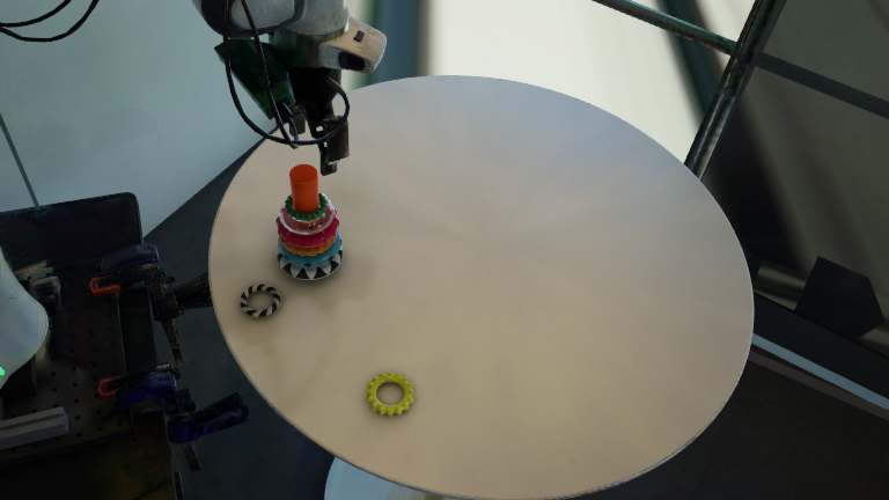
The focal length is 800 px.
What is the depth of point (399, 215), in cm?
138.4
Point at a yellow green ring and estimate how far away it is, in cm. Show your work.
Pixel: (406, 402)
Opposite edges: (368, 388), (413, 399)
Size in the image = sqrt((413 - 368)^2 + (399 - 388)^2) = 46 px
Physical size: about 6.7 cm
Depth = focal length * physical size / size in the image = 800 * 6.7 / 46 = 116.5 cm
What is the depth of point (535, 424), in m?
1.15
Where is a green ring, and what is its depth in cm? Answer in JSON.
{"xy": [307, 217], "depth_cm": 118.7}
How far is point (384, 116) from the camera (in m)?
1.55
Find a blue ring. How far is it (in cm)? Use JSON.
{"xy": [300, 259], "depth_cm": 124.0}
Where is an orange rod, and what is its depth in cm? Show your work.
Pixel: (303, 201)
Opposite edges: (303, 164), (305, 215)
Size in the image = sqrt((305 - 303)^2 + (215 - 164)^2) = 51 px
Physical size: about 7.8 cm
Depth = focal length * physical size / size in the image = 800 * 7.8 / 51 = 122.4 cm
